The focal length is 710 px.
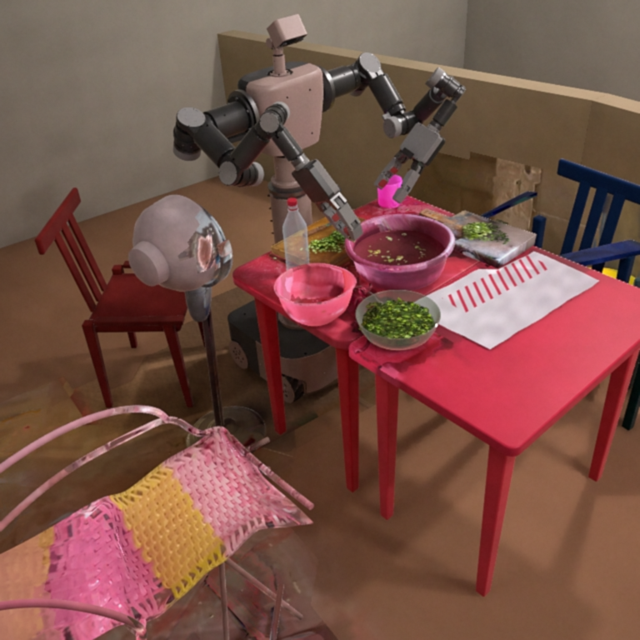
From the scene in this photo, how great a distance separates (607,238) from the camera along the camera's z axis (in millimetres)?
2791

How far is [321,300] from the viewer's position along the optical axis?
2239 millimetres

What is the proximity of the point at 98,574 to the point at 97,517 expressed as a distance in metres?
0.18

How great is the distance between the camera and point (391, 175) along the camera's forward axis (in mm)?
2596

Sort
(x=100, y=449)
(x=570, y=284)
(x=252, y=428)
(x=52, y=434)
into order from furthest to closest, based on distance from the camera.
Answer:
1. (x=252, y=428)
2. (x=570, y=284)
3. (x=100, y=449)
4. (x=52, y=434)

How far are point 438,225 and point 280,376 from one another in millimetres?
820

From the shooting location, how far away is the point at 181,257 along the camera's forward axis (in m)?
2.16

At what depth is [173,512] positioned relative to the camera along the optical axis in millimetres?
2002

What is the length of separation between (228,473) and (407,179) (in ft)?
3.87

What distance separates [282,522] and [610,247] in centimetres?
166.1

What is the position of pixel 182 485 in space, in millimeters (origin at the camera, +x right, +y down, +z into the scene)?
(-400, 480, 2054)

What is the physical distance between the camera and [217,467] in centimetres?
208.9

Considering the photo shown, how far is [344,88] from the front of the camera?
262.8cm

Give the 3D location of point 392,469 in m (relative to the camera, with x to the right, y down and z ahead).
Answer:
(0.241, 0.495, 2.343)

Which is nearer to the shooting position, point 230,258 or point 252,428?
point 230,258

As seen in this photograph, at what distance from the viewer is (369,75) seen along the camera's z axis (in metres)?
2.64

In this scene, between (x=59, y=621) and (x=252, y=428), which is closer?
(x=59, y=621)
